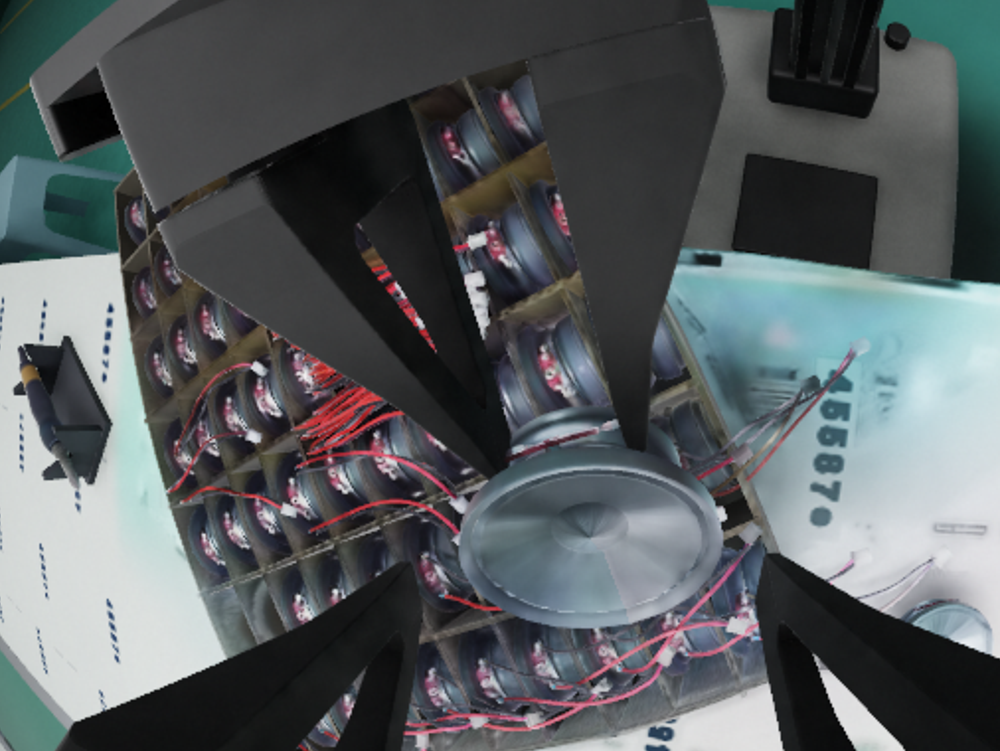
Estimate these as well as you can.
In the left-right direction, the brown grid tray at x=246, y=603 is displaced from the claw by 7.6 inches to the left.
I need to move sideways to line up with the surface at x=864, y=734, and the move is 6.1 inches to the right.
The up/down offset of the surface at x=864, y=281 from the tool axis, in the gripper's frame, is 1.1 inches up.
